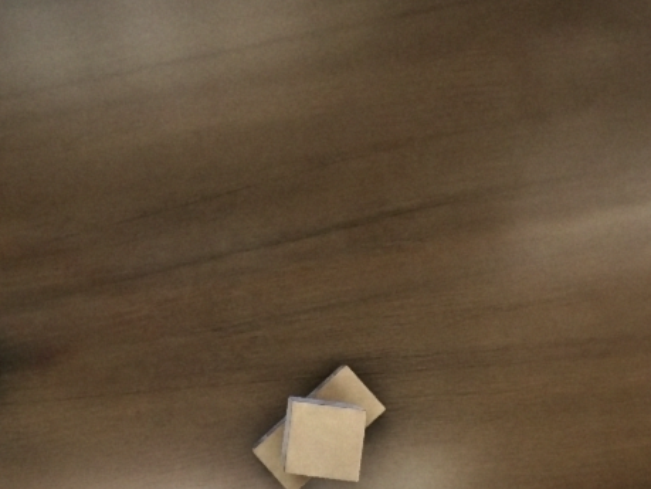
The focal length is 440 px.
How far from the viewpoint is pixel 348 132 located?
0.814ft

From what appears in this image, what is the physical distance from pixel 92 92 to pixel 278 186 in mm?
104

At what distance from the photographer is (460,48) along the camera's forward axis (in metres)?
0.268

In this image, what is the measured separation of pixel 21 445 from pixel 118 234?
11.6cm

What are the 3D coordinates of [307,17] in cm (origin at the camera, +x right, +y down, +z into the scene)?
(-1.5, -10.3, 26.2)

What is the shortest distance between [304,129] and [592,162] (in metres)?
0.147

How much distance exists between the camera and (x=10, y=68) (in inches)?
9.21

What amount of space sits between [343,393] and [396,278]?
6.6cm

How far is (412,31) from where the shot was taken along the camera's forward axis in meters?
0.267

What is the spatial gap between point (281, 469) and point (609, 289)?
0.188 metres

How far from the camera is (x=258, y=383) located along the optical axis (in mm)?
205

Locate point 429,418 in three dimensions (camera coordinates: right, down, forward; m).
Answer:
(0.049, 0.091, 0.212)

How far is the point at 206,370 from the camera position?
20.3 cm

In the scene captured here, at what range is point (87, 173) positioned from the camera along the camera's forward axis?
22.4cm

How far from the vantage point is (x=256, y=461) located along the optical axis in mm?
193

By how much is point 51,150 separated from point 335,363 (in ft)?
0.582

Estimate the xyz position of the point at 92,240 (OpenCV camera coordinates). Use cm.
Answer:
(-12.0, 0.2, 21.5)

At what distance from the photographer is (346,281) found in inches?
8.90
